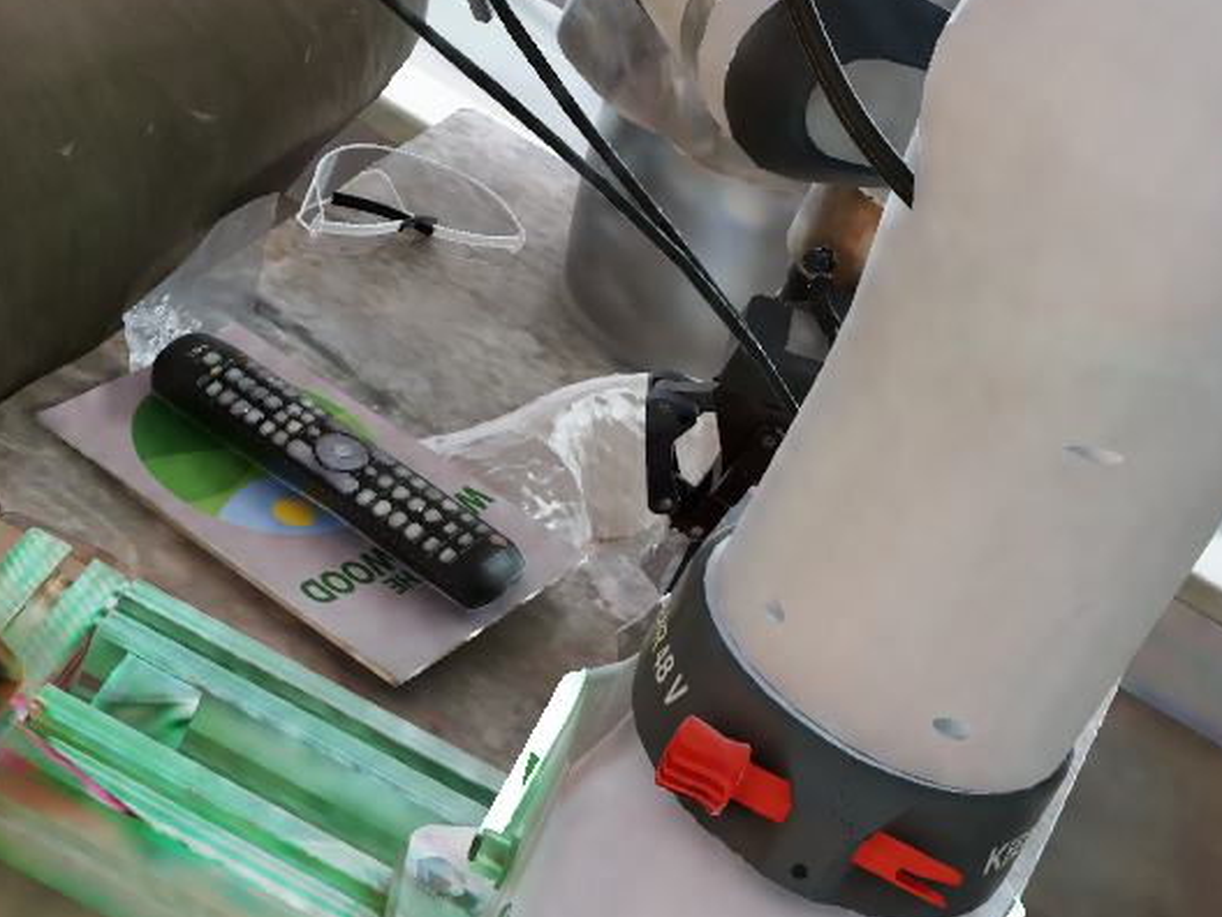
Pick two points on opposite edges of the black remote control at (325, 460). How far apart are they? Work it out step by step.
Actual size ≈ 21.1 cm
Opposite edges: (162, 347), (509, 588)
Size in pixels = √((509 − 162)² + (588 − 347)²) = 422 px
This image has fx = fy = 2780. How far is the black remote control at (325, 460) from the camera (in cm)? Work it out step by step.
Depth = focal length × actual size ÷ size in pixels = 2780 × 21.1 ÷ 422 = 139.0 cm
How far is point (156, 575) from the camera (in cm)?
126.0
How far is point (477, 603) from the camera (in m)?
1.285
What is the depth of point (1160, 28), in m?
0.551
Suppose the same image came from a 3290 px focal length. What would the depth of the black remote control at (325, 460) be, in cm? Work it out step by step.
Depth = focal length × actual size ÷ size in pixels = 3290 × 21.1 ÷ 422 = 164.5 cm
